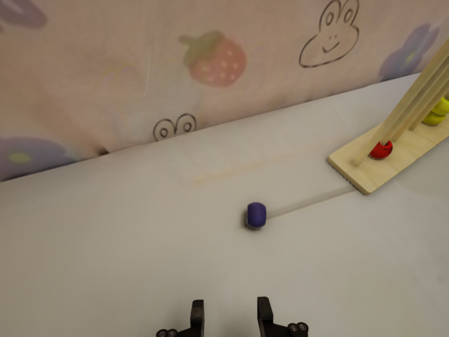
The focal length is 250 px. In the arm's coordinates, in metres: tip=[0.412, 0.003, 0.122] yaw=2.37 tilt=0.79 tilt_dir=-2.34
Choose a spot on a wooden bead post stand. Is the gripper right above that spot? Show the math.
Wooden bead post stand: at (363, 175)
Spot straight below the gripper: (229, 320)
Error right in the image ≈ 0.180 m
Error up in the image ≈ 0.148 m
Image right, in the arm's axes = (cos(yaw), sin(yaw)) = (cos(2.37), sin(2.37)) = (-0.717, 0.697)
Image up, in the arm's axes = (-sin(yaw), cos(yaw)) = (-0.697, -0.717)
Move = error right × image right + error up × image up = 0.180 × (-0.717, 0.697) + 0.148 × (-0.697, -0.717) = (-0.232, 0.019) m
Target = tip + move = (0.412, 0.003) + (-0.232, 0.019) = (0.180, 0.022) m
Length of the move = √((-0.232)² + 0.019²) = 0.233 m
Lined up (within 0.02 m)? 0.233 ≥ 0.02, so no
